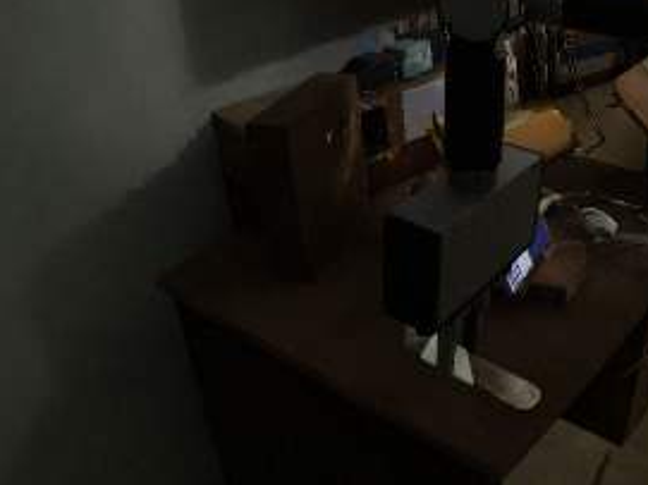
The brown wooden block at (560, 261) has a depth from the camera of 74 centimetres.
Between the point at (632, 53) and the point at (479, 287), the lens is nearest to the point at (479, 287).
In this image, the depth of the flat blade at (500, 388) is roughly 57 centimetres.
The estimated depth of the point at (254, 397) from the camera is 81 centimetres.
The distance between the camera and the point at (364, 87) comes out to 92 centimetres.
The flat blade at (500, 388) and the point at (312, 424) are 24 centimetres apart.
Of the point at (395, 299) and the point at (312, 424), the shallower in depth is the point at (395, 299).
